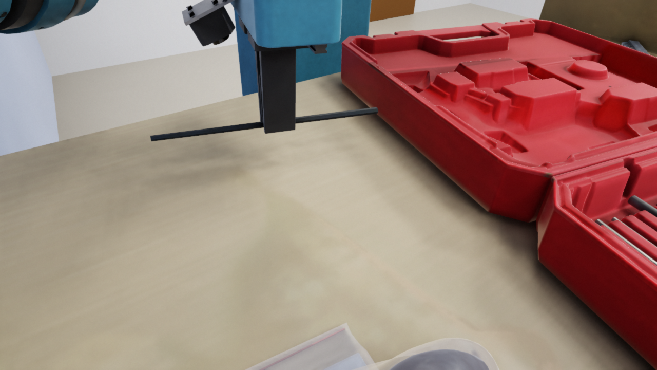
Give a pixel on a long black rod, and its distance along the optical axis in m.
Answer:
[244,127], 0.306 m

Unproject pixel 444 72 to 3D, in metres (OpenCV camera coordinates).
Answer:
(0.117, -0.114, 0.413)

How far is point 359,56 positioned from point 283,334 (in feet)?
0.95

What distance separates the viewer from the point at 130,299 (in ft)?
0.72

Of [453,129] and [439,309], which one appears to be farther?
[453,129]

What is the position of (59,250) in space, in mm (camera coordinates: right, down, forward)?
(-164, 40, 247)

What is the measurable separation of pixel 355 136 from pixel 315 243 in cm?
14.2

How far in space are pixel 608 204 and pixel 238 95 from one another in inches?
83.12

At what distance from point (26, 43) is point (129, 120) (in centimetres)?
49.0

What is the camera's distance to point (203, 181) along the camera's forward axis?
30.9cm

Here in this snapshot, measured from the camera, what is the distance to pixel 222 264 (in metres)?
0.24

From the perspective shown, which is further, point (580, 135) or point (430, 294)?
point (580, 135)

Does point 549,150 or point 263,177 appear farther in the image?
point 549,150

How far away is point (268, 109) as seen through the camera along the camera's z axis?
0.29 metres

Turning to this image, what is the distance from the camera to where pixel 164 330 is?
0.21m

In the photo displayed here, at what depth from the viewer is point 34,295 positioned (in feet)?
0.72

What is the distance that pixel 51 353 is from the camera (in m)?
0.19

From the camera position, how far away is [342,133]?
37.6 centimetres
